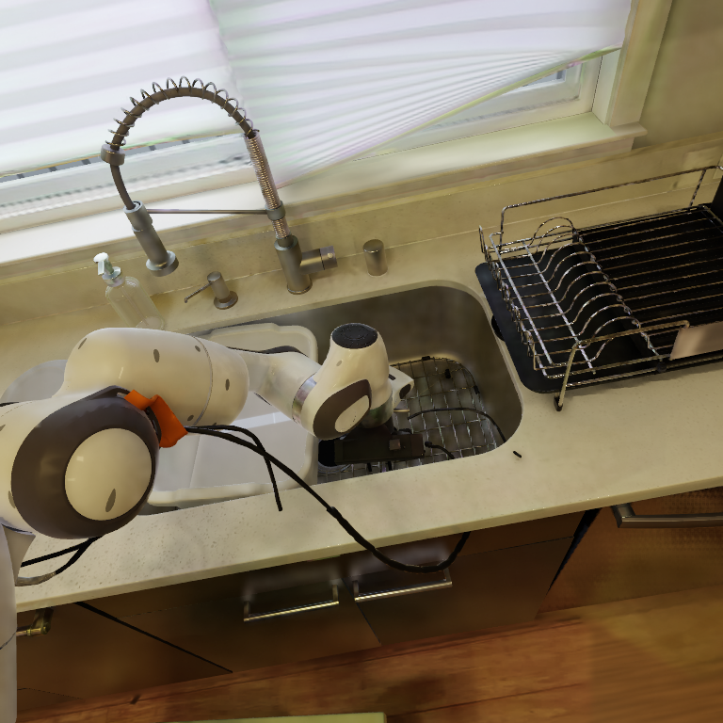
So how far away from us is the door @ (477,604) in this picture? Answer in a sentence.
Looking through the camera, the door @ (477,604) is about 44.5in away.

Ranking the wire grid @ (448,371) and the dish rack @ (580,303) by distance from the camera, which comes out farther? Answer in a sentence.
In this photo, of the wire grid @ (448,371) and the dish rack @ (580,303), the more distant one is the wire grid.

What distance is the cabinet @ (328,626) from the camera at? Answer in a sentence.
The camera is separated from the cabinet @ (328,626) by 43.9in.

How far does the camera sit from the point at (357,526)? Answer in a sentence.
From the viewpoint of this photo, the point at (357,526) is 28.5in away.

